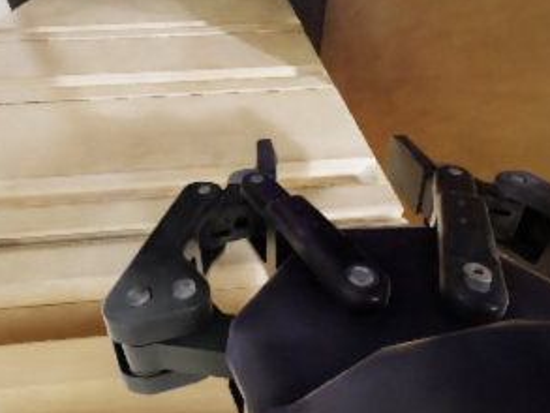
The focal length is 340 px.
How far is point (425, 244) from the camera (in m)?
0.093
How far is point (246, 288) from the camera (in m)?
0.169
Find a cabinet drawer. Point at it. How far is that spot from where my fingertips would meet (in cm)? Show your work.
Where the fingertips would meet: at (328, 149), depth ≈ 17.4 cm
Cabinet drawer: at (188, 15), depth ≈ 44.6 cm
Forward = object depth - fingertip depth = 44.6 - 17.4 = 27.2 cm
Right of the fingertips ≈ -12.8 cm
Down from the fingertips ≈ -18.0 cm
Total distance = √(forward² + right² + down²) = √(27.2² + (-12.8)² + (-18.0)²) = 35.0 cm
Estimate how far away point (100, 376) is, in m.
0.139
